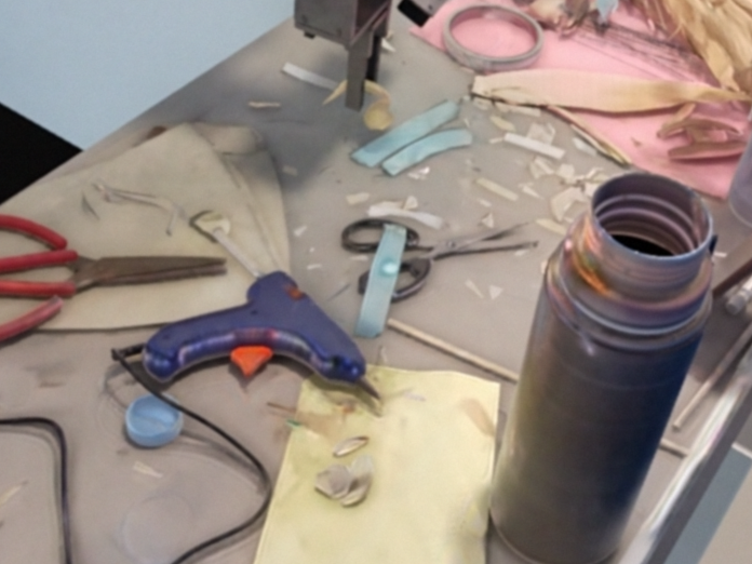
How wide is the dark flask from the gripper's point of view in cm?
The dark flask is roughly 8.2 centimeters across.
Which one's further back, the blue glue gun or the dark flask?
Of the blue glue gun and the dark flask, the one sitting further away is the blue glue gun.
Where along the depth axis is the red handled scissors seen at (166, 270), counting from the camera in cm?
Relative to the camera, the red handled scissors seen at (166, 270) sits at a depth of 79.8 centimeters.
